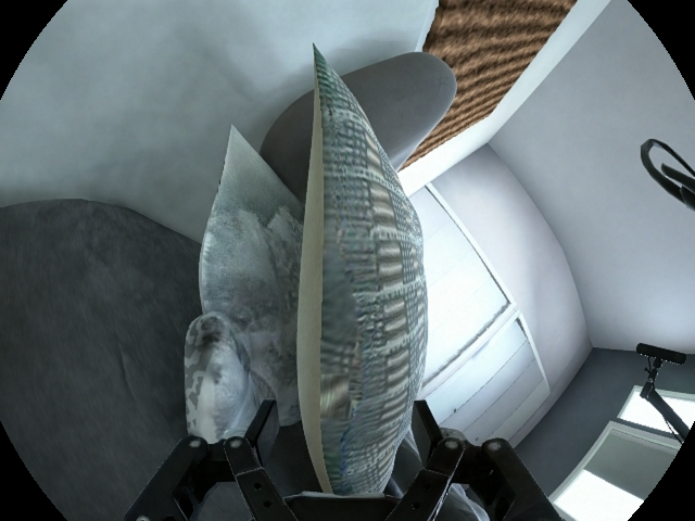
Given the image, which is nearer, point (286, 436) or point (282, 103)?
point (286, 436)

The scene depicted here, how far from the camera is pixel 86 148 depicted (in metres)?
0.144

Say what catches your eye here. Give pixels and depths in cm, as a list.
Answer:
- plaid pillow (366, 357): 16.4 cm

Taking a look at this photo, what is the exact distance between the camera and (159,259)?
0.271m

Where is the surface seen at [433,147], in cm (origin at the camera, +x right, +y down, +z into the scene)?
(52.1, -68.5, 143.4)

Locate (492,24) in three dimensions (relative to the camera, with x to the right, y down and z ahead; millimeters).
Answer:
(462, -753, 505)

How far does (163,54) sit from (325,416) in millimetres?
322

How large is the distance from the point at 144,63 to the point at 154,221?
0.241 metres

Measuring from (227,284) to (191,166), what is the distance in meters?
0.208

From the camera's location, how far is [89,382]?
0.094 meters

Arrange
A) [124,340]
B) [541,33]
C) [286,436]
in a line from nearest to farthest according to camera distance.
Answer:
[124,340] < [286,436] < [541,33]

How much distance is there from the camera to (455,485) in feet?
3.796

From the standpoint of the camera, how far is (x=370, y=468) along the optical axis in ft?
0.583

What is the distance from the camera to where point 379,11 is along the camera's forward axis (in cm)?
23.0

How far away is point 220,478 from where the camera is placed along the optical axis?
0.079m

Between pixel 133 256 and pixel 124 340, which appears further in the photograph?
pixel 133 256

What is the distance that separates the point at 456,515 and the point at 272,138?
0.531m

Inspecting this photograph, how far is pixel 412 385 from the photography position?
204 mm
